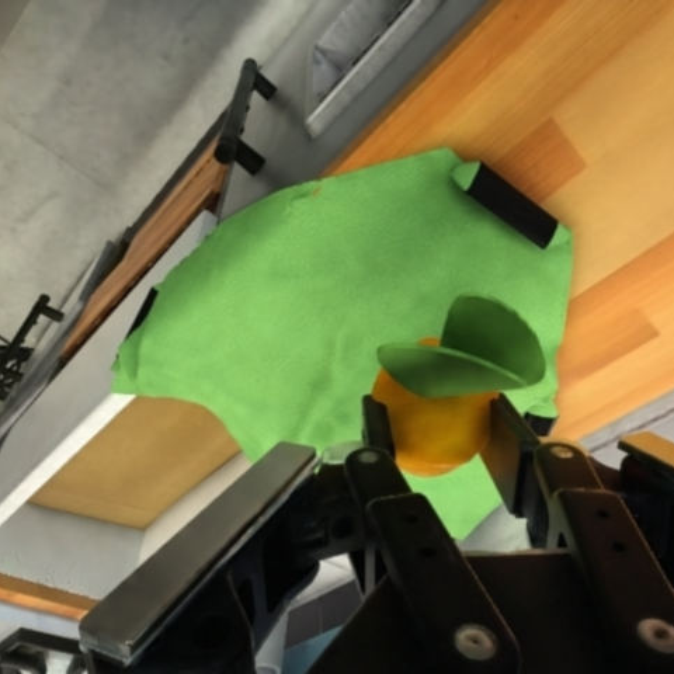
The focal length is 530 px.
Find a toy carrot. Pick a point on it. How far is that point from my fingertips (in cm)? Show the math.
Where the fingertips would meet: pixel (430, 417), depth ≈ 17.3 cm
Toy carrot: pixel (445, 430), depth ≈ 15.6 cm
Forward = object depth - fingertip depth = 15.6 - 17.3 = -1.7 cm
Right of the fingertips ≈ 0.2 cm
Down from the fingertips ≈ 0.1 cm
Straight-line distance = √(forward² + right² + down²) = √((-1.7)² + 0.2² + 0.1²) = 1.7 cm
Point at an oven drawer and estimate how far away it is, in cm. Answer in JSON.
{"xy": [68, 318], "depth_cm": 73.5}
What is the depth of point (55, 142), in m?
0.772
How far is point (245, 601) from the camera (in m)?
0.103
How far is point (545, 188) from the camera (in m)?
0.232
